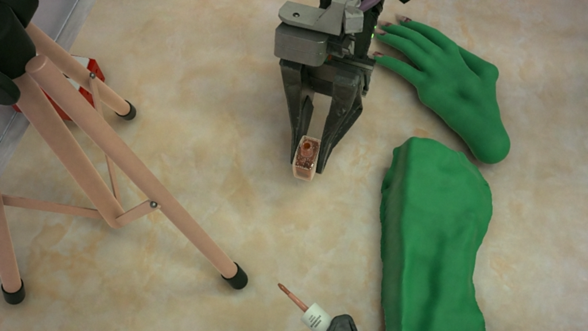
How far away from the viewer does the small bottle seen at (303, 159) sit? Report lengths in cm. Roughly is fine.
=> Roughly 56 cm.
Where along the depth axis is the pink music stand seen at (47, 74), counting from the camera? Report lengths in cm. Roughly is fine.
=> Roughly 33 cm.
Distance of the green cloth seen at (423, 260) from the lens? Report lengths in cm. Roughly is fine.
=> Roughly 53 cm.
In this image, which is closer: point (146, 10) or the white nail polish cap seen at (320, 318)?
=> The white nail polish cap seen at (320, 318).
